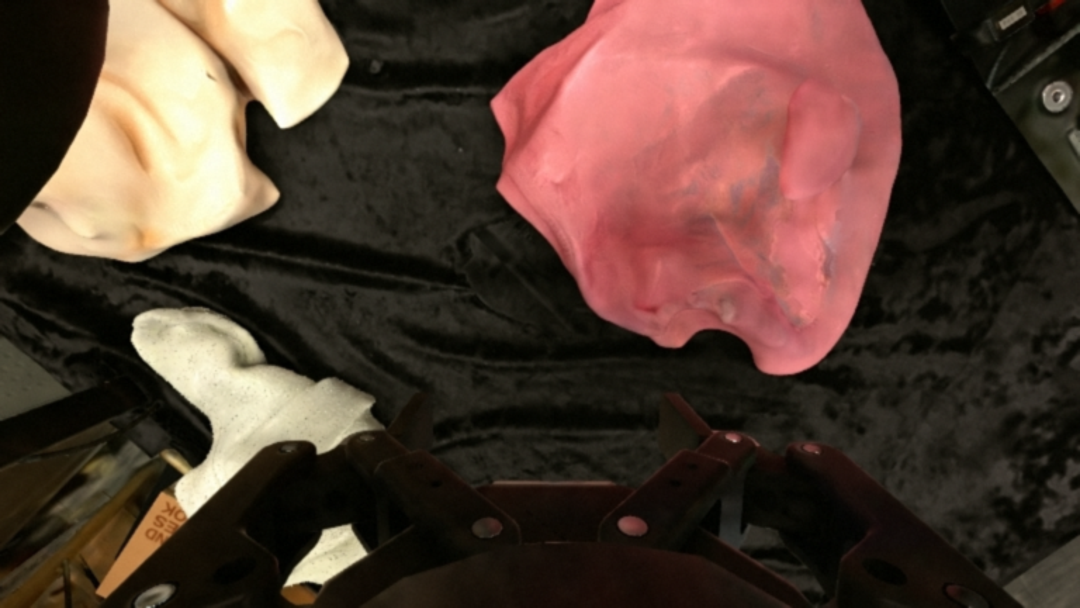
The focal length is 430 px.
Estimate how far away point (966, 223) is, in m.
0.29
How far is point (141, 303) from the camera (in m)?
0.31
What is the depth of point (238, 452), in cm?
26.5
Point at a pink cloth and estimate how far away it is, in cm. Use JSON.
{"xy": [731, 204], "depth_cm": 26.9}
